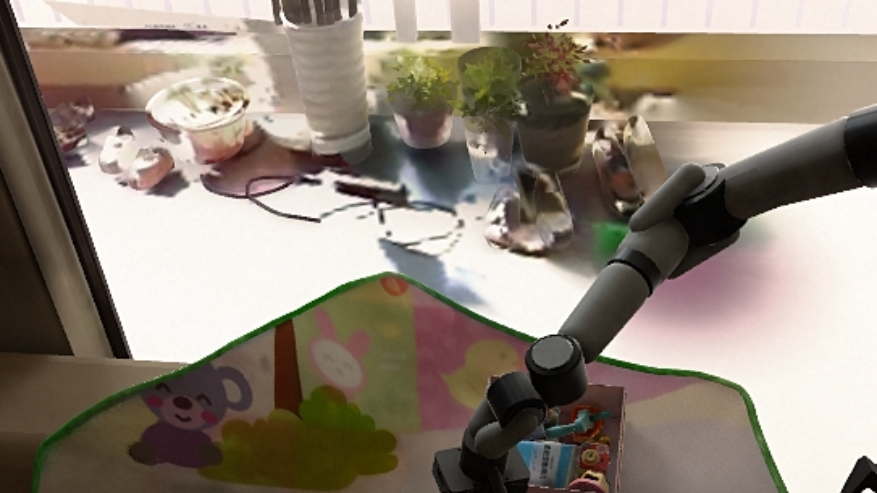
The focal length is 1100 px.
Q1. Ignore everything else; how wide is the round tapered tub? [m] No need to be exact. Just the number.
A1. 0.3

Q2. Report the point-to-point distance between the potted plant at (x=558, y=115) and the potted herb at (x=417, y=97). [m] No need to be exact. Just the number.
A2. 0.5

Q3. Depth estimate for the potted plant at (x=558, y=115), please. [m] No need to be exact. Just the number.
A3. 2.8

